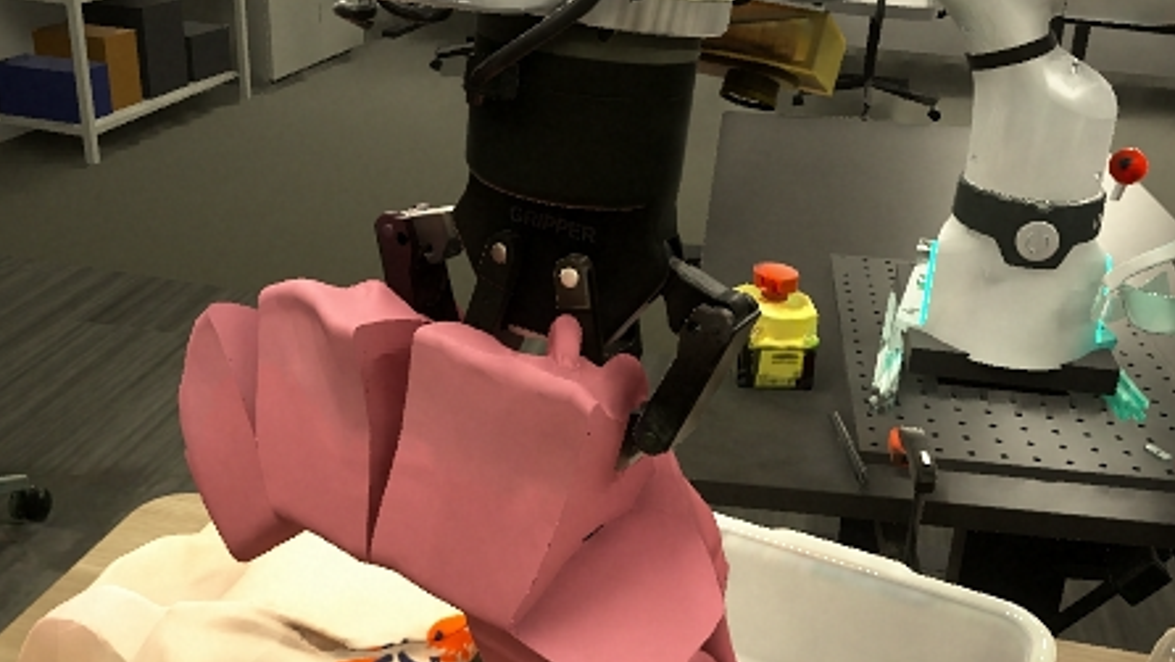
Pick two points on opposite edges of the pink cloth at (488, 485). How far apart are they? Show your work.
Actual size: about 22.5 cm
Endpoints: (196, 319), (726, 621)
Apparent size = sqrt((726 - 196)^2 + (621 - 319)^2) = 610 px
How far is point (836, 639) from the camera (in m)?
0.750
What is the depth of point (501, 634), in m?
0.406
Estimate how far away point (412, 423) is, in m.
0.392
